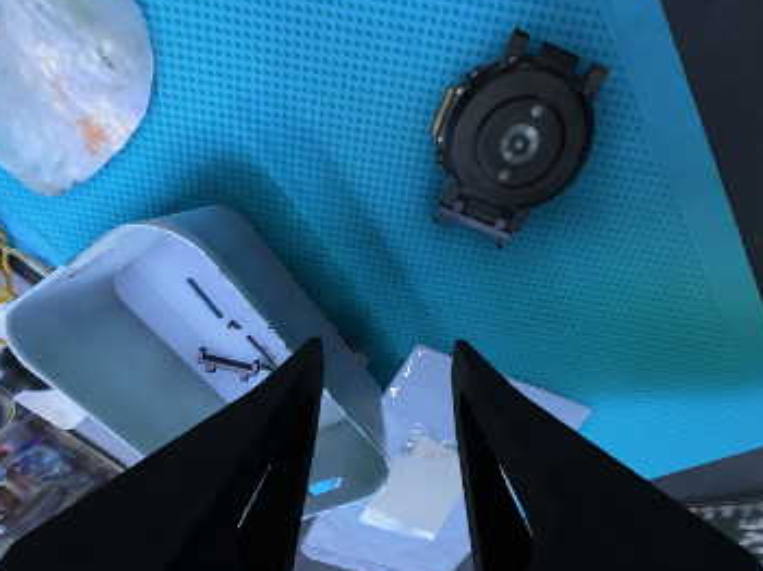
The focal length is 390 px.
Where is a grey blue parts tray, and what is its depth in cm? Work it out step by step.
Position in the image: (66, 327)
Edge pixels: (131, 448), (313, 303)
Span in pixels = sqrt((313 - 131)^2 + (448 - 303)^2) = 233 px
Real span ≈ 9.1 cm
Depth = focal length * real span / span in pixels = 390 * 9.1 / 233 = 15.2 cm
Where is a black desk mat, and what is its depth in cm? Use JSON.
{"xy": [761, 114], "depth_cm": 12.4}
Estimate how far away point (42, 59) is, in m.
0.12
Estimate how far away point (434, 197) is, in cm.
14.1
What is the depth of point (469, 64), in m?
0.12
